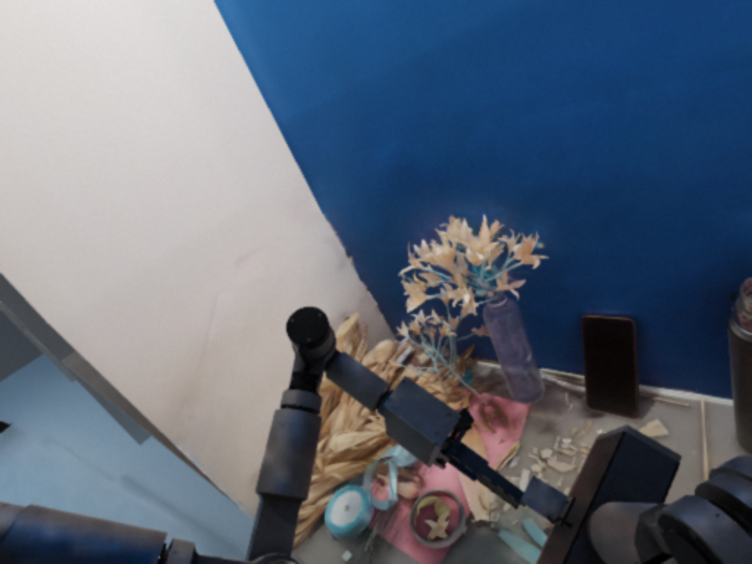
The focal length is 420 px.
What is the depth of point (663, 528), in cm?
20.7
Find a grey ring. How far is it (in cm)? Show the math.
Position in the image: (425, 542)
Edges: (437, 487), (437, 548)
Apparent size = 548 - 487 = 61 px
Physical size ≈ 9.0 cm
Depth = focal length * physical size / apparent size = 420 * 9.0 / 61 = 62.0 cm
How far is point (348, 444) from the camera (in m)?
0.757
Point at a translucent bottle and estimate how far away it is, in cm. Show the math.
Position in the image: (513, 366)
Edges: (496, 352), (530, 341)
Apparent size = sqrt((530 - 496)^2 + (352 - 341)^2) = 36 px
Physical size ≈ 6.0 cm
Depth = focal length * physical size / apparent size = 420 * 6.0 / 36 = 70.0 cm
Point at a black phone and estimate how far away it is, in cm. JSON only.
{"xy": [601, 384], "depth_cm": 68.4}
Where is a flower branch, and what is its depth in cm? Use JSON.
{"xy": [481, 331], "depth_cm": 75.9}
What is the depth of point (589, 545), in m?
0.307
